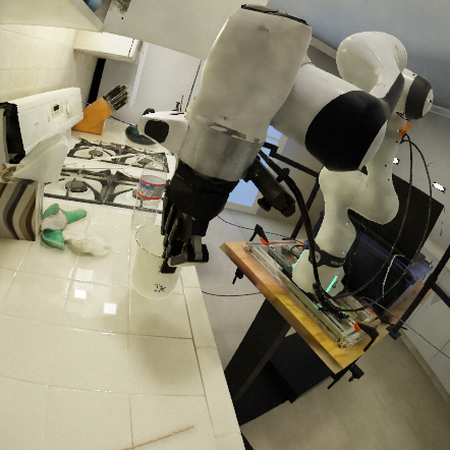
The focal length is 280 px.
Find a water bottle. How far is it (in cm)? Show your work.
Position in the image: (145, 199)
Edge pixels: (137, 189), (162, 195)
Size in the image = sqrt((162 - 137)^2 + (195 - 189)^2) = 26 px
True size: about 6.3 cm
Distance = focal length * true size / size in the image = 280 * 6.3 / 26 = 67.8 cm
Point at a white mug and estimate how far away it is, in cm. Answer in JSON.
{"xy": [158, 283], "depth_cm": 41.9}
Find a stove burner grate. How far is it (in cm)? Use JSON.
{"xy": [98, 194], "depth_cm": 76.7}
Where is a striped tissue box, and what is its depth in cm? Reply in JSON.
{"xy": [6, 201], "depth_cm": 45.3}
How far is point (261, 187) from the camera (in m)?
0.31
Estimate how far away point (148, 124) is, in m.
0.27
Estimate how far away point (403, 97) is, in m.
0.43
